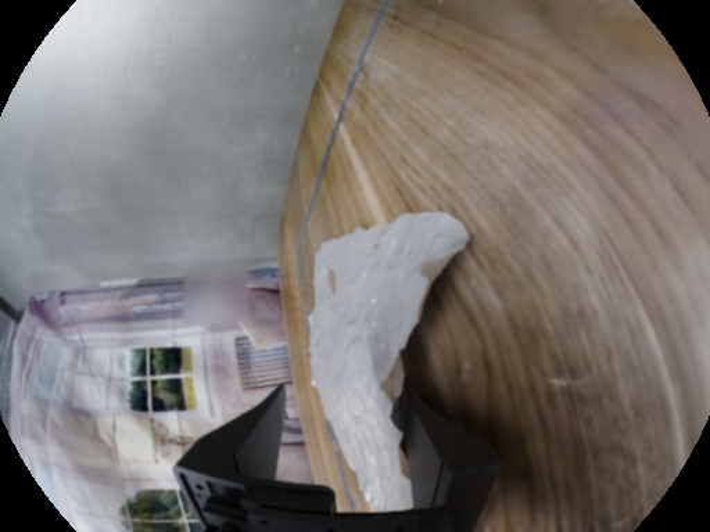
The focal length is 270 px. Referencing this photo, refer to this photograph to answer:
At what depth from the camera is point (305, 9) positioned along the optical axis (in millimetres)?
290

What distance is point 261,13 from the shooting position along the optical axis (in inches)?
10.93

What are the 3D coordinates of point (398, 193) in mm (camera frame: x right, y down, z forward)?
(30, -50, 177)

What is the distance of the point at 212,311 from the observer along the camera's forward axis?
0.630m

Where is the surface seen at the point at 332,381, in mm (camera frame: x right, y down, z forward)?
(-23, 114, 244)

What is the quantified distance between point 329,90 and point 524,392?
1.358ft

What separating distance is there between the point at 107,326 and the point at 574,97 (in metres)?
0.921

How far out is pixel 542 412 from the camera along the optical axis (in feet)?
0.248

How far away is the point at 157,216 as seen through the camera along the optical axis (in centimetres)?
56.8

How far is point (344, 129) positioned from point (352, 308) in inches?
7.73

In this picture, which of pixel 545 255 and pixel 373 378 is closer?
pixel 545 255

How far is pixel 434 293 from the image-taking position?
14.4cm

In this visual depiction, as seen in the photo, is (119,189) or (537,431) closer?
(537,431)

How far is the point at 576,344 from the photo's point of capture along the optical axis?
2.68 inches

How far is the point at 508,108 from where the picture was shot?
0.296ft

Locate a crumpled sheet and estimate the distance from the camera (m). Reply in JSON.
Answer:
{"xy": [382, 315], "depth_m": 0.190}

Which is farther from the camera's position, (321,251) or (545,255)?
(321,251)

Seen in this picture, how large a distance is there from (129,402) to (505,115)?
794mm
